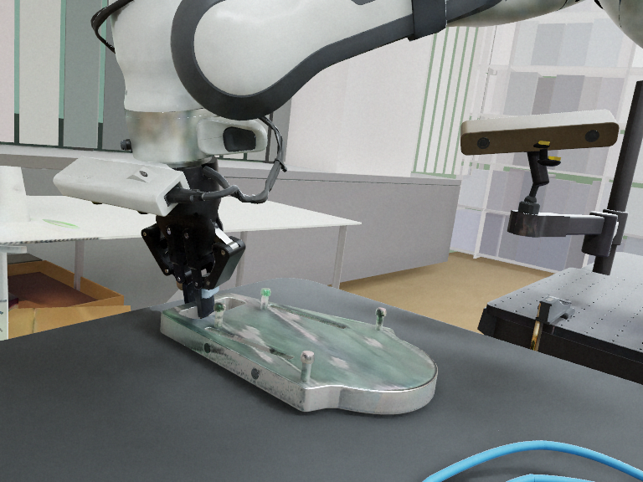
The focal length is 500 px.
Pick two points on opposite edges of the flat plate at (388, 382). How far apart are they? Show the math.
Actual span ~ 27.7 cm
Edges: (160, 328), (436, 376)
Span in pixels = sqrt((436 - 160)**2 + (376 - 328)**2) = 280 px
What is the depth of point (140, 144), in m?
0.464
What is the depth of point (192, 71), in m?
0.358
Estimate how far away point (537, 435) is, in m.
0.416
